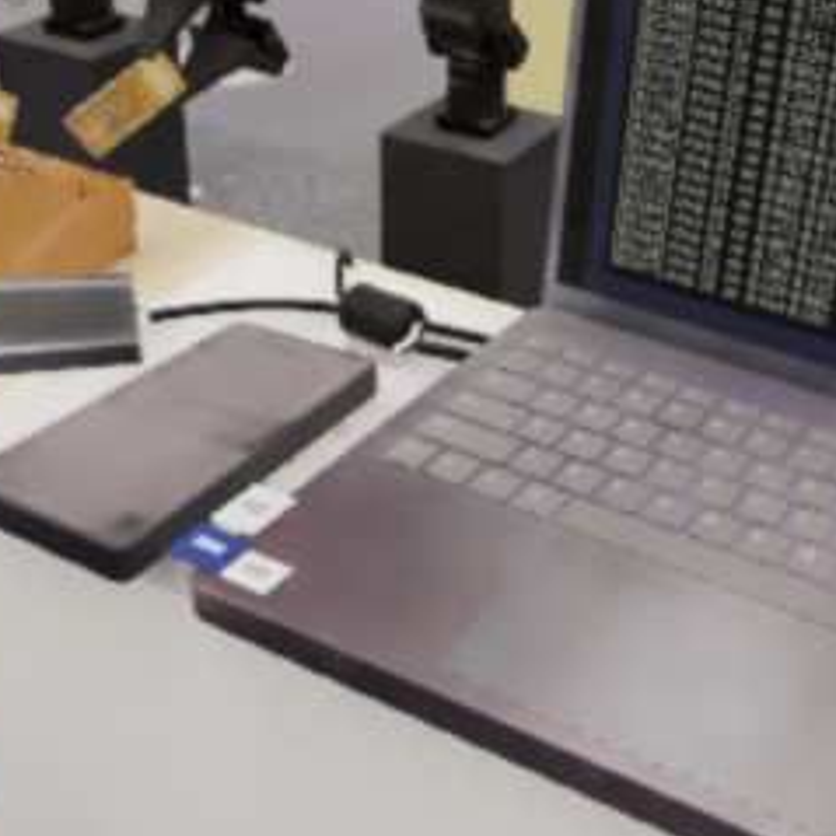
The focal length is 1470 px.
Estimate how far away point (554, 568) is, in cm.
46.5
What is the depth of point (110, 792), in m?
0.561
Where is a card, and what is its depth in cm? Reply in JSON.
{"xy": [162, 85], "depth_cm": 108.1}
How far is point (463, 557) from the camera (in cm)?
46.7
